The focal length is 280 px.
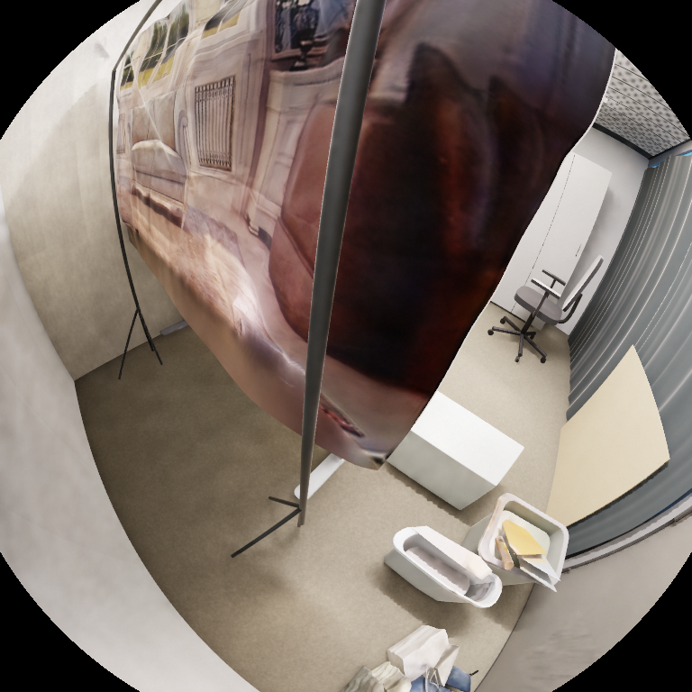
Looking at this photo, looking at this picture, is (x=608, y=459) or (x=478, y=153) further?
(x=608, y=459)

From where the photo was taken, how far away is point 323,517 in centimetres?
102.0

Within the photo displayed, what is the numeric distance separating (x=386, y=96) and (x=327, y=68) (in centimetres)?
12.7

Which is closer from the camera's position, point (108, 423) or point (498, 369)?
point (108, 423)

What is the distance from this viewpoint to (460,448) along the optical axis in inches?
39.99

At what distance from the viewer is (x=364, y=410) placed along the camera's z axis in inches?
17.41

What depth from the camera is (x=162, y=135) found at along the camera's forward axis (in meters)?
0.488

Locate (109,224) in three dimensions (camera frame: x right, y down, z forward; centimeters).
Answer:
(-129.4, -66.3, 102.3)

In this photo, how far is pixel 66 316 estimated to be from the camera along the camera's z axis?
1.020 m

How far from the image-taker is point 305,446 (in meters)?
0.451

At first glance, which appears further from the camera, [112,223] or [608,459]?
[112,223]

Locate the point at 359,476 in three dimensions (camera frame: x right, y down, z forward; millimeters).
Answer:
(61, 606, 1195)

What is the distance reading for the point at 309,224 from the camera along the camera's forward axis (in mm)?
305

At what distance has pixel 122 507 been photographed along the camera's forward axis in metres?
0.809

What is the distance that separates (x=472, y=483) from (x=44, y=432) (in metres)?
1.682

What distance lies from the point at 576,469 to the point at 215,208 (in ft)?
6.240

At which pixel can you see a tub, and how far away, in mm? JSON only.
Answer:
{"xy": [437, 557], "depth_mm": 774}

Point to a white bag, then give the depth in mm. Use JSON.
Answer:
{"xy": [426, 643], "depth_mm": 508}

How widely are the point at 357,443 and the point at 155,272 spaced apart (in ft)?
3.162
